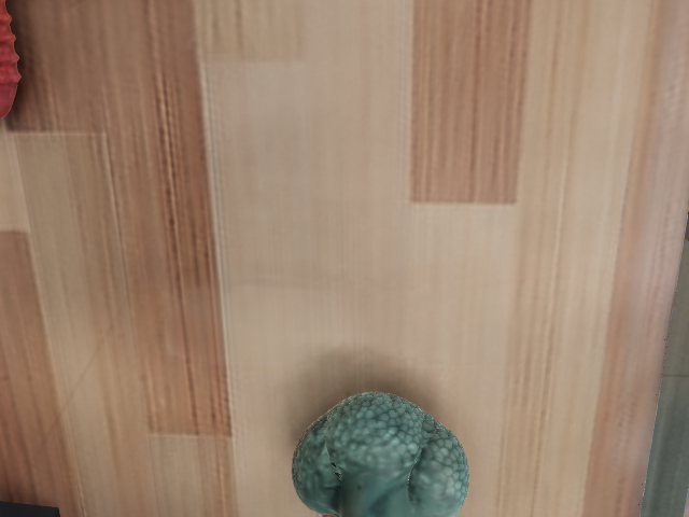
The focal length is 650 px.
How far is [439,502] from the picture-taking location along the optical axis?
0.182 m

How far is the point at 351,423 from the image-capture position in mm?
187

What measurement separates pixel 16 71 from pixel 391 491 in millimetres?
157

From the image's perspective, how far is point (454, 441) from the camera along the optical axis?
0.191 m

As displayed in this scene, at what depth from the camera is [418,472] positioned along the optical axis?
0.183m

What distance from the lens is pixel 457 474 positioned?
185 millimetres

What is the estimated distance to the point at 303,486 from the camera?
0.635 ft

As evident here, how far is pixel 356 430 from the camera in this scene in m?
0.185

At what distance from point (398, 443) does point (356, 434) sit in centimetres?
1.2

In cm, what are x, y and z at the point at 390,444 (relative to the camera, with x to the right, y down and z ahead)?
(1.3, 5.2, 18.2)

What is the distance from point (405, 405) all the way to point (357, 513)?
0.035m

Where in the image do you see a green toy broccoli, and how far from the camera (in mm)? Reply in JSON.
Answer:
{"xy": [380, 444], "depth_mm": 182}

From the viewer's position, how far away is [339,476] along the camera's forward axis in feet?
0.618

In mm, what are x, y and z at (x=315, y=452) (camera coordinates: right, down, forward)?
(-8, 57, 190)
